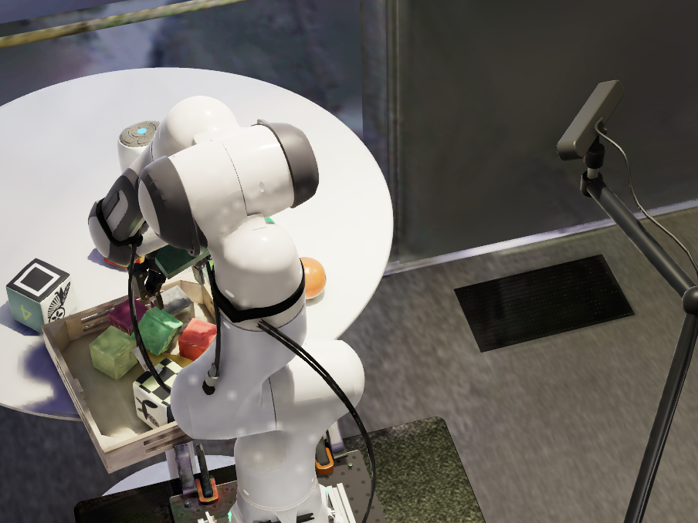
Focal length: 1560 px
The point at (112, 433) lies at roughly 2.45 metres from the camera.
The vector from the point at (612, 490) to the light green cube at (116, 355) has a length of 1.58 metres.
The distance from the camera to the light green cube at (116, 355) is 2.50 metres.
